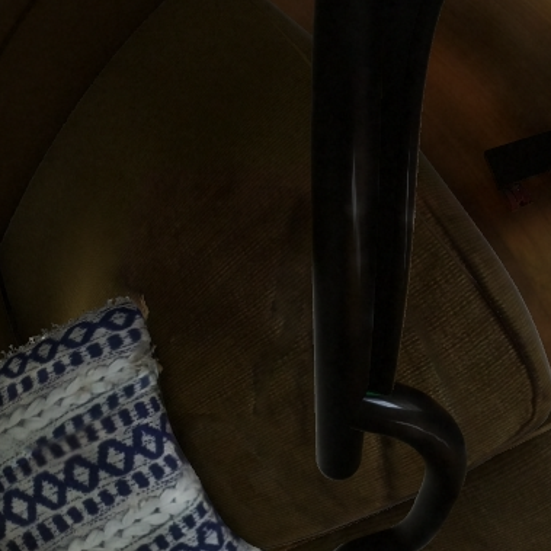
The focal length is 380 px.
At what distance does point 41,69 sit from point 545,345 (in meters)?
1.034

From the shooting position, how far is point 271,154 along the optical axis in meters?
0.324

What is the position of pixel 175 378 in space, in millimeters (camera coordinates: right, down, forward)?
(-112, 108, 393)

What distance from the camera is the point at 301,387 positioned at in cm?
32.4

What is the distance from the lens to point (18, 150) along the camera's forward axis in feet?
1.838

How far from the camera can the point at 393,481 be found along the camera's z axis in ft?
0.974

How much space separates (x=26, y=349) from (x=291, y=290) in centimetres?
31.0

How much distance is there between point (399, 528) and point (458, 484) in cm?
2.0

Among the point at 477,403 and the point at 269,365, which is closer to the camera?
the point at 477,403

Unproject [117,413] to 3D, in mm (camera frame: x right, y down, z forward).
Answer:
(-167, 133, 349)

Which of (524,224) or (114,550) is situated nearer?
(114,550)

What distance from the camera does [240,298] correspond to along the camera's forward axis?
0.347 meters

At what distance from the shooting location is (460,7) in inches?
26.92

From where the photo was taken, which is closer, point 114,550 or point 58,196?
point 114,550

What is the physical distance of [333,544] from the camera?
0.348m

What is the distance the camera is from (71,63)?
0.491 metres

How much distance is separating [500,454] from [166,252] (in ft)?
1.264
